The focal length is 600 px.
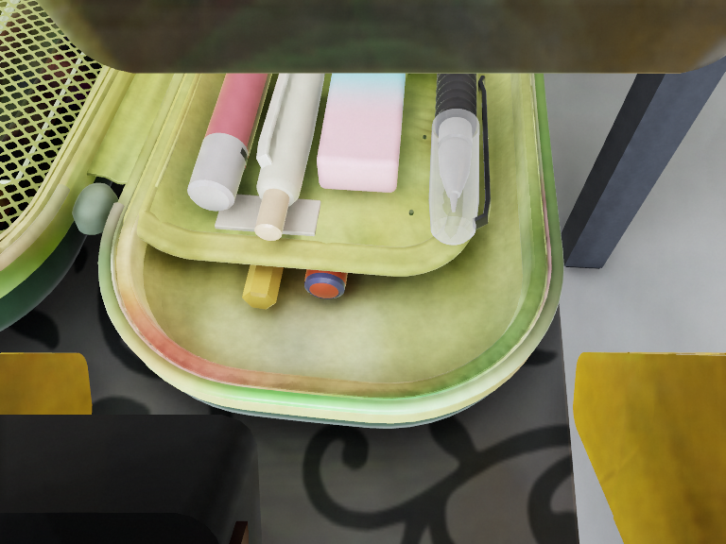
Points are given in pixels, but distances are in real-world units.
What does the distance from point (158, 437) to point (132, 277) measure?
0.106 meters

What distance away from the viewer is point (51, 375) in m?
0.103

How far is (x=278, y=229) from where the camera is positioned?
13.5 cm

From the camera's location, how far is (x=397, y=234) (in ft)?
0.470

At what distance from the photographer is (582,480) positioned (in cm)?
54.5

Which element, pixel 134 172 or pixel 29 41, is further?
pixel 29 41

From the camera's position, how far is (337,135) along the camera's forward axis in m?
0.145

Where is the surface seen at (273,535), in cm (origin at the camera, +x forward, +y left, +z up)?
(12.2, 1.8, -5.4)

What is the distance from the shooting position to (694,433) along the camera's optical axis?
3.01 inches

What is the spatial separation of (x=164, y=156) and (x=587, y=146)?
0.723 meters

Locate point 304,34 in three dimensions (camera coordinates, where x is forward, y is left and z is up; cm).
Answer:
(2.9, 0.3, 1.2)

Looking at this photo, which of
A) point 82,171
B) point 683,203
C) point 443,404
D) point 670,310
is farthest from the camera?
point 683,203

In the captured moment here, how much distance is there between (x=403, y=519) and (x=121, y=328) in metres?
0.069

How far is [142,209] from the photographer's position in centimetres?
13.7

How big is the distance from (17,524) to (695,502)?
0.080 metres

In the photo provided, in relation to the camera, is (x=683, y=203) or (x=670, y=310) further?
(x=683, y=203)

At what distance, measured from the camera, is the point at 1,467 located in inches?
1.05
